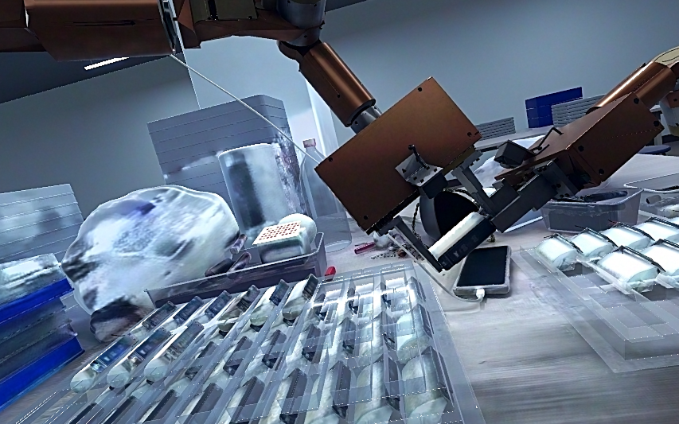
Query: what depth is pixel (295, 206) at
Report lengths in inches.
Result: 42.1
Query: Length of the straight line joining the clear plastic tray near (664, 305) and the white rounded block near (457, 246)? Report lengths in inches.
Result: 10.8
Query: So how far is pixel (396, 120) from pixel (172, 311)? Report lengths in inches.
Result: 18.7
